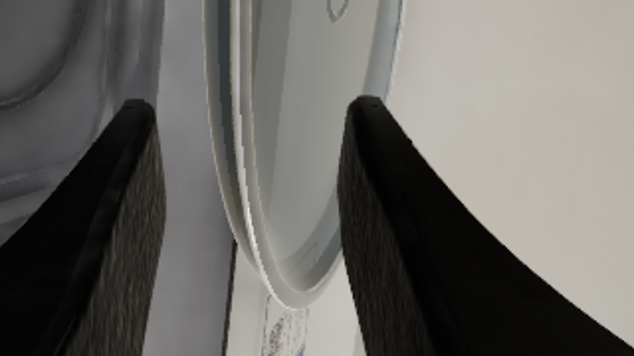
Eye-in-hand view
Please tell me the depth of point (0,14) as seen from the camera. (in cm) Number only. 37.2
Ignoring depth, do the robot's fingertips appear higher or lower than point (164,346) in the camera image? higher
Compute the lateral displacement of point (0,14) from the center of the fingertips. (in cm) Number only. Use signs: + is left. +15.1
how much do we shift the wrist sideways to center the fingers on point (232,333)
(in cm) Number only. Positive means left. +0.6
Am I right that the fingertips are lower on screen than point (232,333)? no
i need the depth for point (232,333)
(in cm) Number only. 18.1
